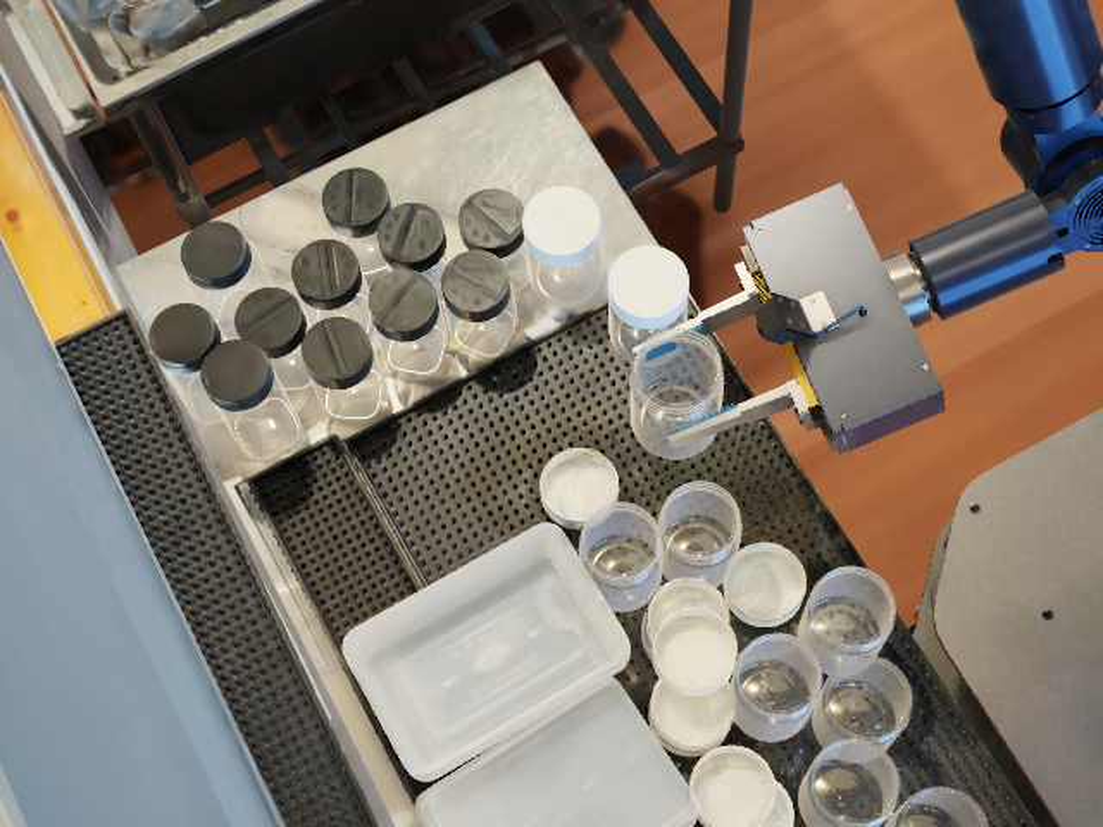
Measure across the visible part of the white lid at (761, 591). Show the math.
Physical size: about 6.4 cm
Opposite edges: (746, 623), (784, 547)
Apparent size = sqrt((784 - 746)^2 + (623 - 547)^2) = 85 px
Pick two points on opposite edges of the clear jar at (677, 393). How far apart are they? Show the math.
Physical size: about 6.0 cm
Opposite edges: (630, 393), (723, 393)
Apparent size = 723 - 630 = 93 px
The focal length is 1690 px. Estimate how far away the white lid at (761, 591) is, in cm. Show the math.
Distance from the camera = focal length * physical size / apparent size = 1690 * 6.4 / 85 = 127.2 cm
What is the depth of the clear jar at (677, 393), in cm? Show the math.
Distance from the camera = focal length * physical size / apparent size = 1690 * 6.0 / 93 = 109.0 cm
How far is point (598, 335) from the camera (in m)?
1.379
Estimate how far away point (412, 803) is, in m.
1.244
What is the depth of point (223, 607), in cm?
114.4
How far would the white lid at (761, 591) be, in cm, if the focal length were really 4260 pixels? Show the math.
Distance from the camera = focal length * physical size / apparent size = 4260 * 6.4 / 85 = 320.8 cm
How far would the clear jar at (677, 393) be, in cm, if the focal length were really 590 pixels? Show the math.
Distance from the camera = focal length * physical size / apparent size = 590 * 6.0 / 93 = 38.1 cm
